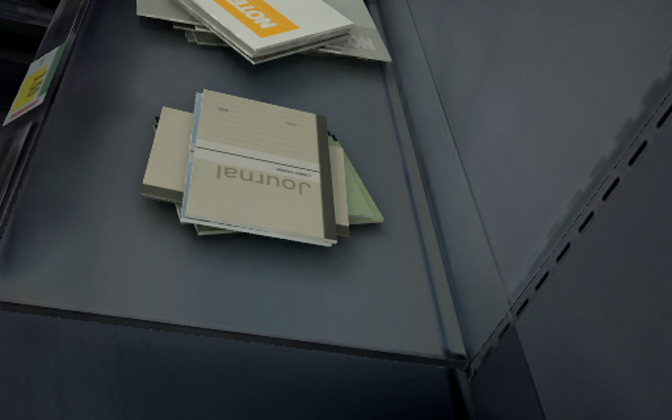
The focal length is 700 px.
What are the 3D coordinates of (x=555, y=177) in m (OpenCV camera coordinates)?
(0.133, -0.019, 0.424)

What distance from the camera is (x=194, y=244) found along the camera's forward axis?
0.470m

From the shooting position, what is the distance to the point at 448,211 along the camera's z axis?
56.2 cm

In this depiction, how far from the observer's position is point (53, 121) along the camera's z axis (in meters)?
0.516

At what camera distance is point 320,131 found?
0.564 m

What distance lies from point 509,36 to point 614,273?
0.758 ft

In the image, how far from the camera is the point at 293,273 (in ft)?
1.572

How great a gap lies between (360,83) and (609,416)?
1.455 ft

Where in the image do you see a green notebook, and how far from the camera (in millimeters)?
[370, 204], 543 millimeters

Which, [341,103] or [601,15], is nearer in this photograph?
[601,15]

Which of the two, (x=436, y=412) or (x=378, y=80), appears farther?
(x=378, y=80)

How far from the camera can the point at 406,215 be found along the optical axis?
0.565 metres

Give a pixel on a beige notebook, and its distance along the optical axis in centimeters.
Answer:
[230,175], 49.1 centimeters

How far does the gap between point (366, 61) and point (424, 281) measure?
305 mm

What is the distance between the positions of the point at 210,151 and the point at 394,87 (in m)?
0.272

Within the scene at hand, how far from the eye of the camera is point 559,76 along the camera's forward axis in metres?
0.439

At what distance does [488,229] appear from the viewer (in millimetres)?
493

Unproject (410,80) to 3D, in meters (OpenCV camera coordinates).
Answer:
(0.074, -0.130, 0.702)

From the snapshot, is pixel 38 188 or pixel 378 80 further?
pixel 378 80
